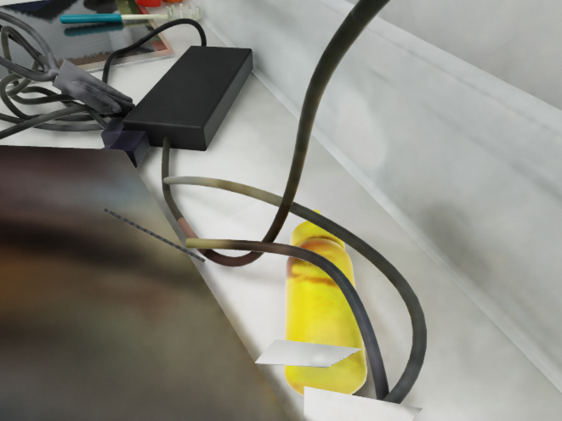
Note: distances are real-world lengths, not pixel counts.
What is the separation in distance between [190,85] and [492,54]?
0.257 metres

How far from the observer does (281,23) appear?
15.02 inches

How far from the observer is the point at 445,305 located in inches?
9.37

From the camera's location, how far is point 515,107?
192mm

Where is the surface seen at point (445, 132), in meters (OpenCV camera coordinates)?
(0.085, -0.040, 0.232)

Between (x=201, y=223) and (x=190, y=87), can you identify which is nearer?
(x=201, y=223)

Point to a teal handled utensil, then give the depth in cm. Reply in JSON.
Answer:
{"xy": [103, 19], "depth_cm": 57.6}

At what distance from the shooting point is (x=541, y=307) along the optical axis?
0.206 metres

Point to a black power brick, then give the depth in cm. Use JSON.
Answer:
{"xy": [188, 88], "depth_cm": 38.8}

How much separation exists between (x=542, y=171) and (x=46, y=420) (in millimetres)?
206

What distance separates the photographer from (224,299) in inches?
9.56

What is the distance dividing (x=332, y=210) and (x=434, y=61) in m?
0.111

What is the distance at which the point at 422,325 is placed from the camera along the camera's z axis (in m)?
0.171

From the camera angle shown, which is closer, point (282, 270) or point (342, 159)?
point (282, 270)

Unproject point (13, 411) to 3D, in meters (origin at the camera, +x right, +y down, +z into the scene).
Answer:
(-0.086, 0.065, 0.141)

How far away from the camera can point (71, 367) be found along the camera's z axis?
16.0 centimetres

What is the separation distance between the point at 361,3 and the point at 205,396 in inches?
5.63

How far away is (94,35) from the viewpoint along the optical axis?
551 millimetres

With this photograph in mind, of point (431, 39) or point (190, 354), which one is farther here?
point (431, 39)
